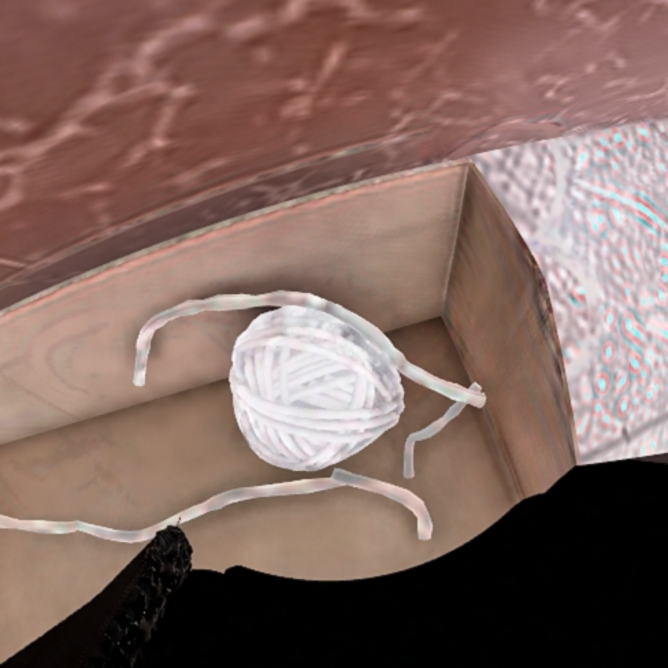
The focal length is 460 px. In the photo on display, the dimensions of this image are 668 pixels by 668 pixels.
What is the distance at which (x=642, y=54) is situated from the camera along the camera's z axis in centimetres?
13.6

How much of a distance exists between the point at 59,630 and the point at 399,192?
0.518 feet

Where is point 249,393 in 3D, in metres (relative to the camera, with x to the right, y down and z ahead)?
(-0.031, 0.022, 0.164)

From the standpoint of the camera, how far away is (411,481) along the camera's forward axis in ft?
0.655

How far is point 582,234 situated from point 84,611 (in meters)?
0.290

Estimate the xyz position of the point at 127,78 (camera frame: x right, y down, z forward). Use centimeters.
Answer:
(-4.7, -6.0, 8.7)

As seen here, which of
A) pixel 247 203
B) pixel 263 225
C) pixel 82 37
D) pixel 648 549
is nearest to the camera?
pixel 648 549

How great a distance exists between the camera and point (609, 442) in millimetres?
251

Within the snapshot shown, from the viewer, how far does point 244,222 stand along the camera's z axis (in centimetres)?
14.7

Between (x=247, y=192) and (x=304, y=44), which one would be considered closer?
(x=304, y=44)

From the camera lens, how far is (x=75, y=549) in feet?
0.648

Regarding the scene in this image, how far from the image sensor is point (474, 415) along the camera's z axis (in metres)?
0.211

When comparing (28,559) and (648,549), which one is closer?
(648,549)

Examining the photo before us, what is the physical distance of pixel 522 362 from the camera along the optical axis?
0.174 m

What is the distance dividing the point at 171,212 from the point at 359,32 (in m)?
0.118

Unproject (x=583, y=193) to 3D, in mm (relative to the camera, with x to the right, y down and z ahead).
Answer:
(154, -88, 244)

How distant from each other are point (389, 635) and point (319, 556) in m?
0.194

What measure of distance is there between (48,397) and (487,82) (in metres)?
0.248

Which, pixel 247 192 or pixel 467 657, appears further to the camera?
pixel 247 192

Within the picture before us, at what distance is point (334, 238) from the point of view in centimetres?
16.7

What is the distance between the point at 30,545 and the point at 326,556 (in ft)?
0.560

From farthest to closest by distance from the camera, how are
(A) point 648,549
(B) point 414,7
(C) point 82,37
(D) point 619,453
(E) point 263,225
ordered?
(D) point 619,453, (E) point 263,225, (B) point 414,7, (C) point 82,37, (A) point 648,549

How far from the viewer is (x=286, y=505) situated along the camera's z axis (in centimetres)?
20.1
